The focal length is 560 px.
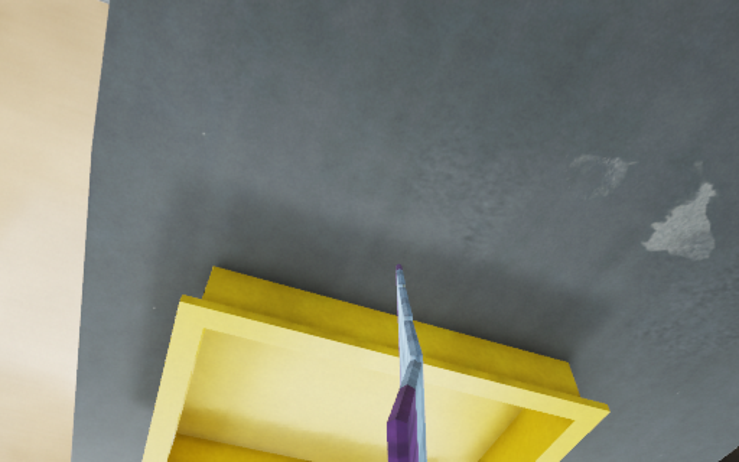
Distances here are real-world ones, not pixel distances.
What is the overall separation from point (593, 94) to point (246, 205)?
271 millimetres

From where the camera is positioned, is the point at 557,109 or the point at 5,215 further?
the point at 5,215

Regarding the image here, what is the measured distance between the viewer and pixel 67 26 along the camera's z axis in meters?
1.11

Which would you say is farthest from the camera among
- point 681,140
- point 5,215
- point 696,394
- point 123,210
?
point 5,215

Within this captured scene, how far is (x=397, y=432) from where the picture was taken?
0.351 feet

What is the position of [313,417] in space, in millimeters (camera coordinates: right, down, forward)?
(-60, 201, 607)

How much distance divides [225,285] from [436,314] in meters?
0.19

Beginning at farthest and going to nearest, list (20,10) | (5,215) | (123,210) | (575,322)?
(5,215) → (20,10) → (575,322) → (123,210)

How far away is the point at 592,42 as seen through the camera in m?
0.37

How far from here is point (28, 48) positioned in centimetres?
114.0

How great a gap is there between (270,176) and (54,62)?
0.97 m

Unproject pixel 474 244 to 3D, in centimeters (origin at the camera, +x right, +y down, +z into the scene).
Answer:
(8.7, 1.1, 47.1)

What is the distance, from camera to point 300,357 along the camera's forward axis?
0.55m

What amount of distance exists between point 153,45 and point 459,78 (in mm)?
206

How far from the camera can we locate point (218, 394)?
0.58 metres

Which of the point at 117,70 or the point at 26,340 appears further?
the point at 26,340

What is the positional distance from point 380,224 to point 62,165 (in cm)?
111.5

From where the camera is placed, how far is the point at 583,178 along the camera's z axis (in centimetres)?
43.3

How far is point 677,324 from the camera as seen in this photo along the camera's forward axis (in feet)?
1.73

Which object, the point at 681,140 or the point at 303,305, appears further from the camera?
the point at 303,305

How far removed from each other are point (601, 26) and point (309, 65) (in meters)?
0.19

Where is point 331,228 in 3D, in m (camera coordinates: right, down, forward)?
(-0.031, -0.002, 0.462)

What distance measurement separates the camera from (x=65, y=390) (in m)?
1.79
